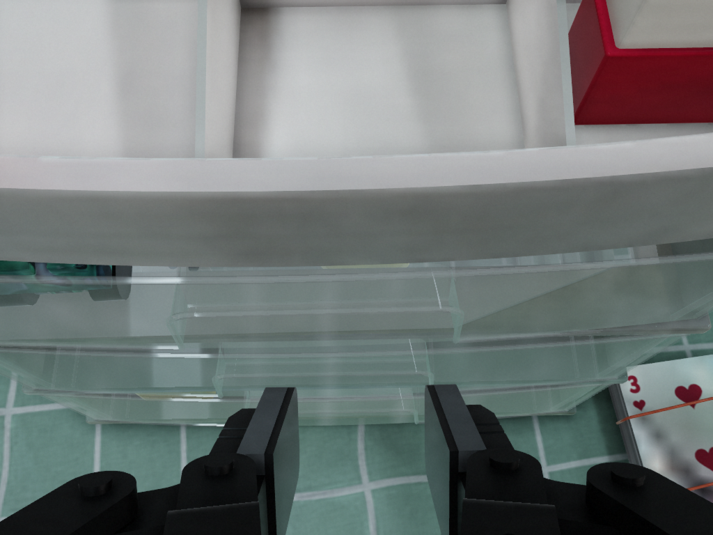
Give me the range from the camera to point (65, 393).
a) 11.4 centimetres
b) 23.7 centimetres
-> b
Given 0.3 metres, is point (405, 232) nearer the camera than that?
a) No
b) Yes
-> b
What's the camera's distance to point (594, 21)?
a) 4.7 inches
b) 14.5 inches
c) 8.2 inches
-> a
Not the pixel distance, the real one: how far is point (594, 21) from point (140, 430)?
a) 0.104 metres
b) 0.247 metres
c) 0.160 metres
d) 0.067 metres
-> b
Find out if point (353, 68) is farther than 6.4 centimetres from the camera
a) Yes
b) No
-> a
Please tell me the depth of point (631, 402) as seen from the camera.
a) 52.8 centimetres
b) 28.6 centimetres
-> b
